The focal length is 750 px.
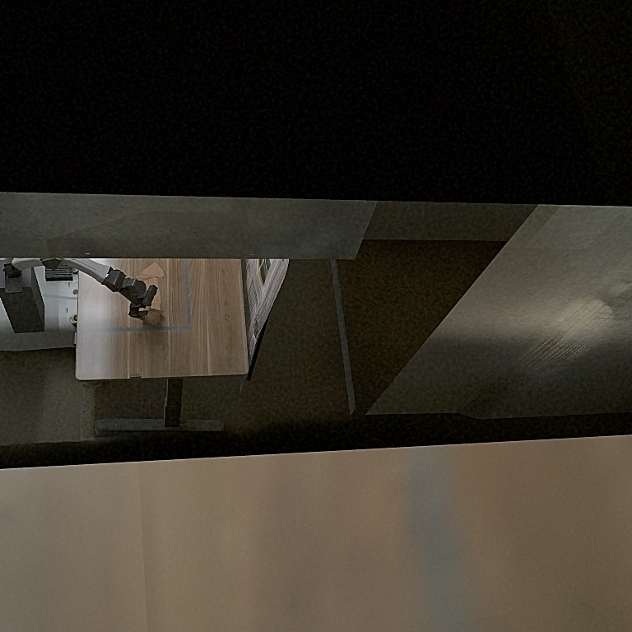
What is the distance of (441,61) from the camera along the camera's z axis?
2.093 m

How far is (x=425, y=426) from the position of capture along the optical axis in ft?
14.047

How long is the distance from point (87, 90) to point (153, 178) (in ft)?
0.965

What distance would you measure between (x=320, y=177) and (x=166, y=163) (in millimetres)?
372

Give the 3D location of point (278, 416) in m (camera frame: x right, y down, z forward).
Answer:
(-0.207, 0.557, 4.132)

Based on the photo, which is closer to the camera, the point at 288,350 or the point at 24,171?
the point at 24,171

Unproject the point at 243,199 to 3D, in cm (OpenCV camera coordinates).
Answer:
(-19.9, -32.3, 207.2)

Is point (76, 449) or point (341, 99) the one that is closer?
point (341, 99)

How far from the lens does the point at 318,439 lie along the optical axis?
4.124m

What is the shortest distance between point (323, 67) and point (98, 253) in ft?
2.774

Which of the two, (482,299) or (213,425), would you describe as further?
(213,425)

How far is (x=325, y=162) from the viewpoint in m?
1.863

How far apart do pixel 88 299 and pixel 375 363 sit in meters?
1.777

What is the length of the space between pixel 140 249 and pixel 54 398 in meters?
2.017

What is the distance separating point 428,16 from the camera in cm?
216.1

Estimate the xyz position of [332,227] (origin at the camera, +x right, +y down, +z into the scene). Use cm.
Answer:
(5.1, -26.5, 223.8)

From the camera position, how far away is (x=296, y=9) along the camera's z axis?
2.068 m

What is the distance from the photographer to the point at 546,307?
3080 mm

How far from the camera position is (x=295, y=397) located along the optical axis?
13.777ft

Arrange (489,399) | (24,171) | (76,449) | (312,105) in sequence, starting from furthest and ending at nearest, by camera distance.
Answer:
(489,399), (76,449), (312,105), (24,171)

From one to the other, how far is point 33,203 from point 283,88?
2.383 ft

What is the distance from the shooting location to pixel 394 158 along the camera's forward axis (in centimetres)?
191.2

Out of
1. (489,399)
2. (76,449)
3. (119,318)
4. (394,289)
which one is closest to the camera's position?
(119,318)
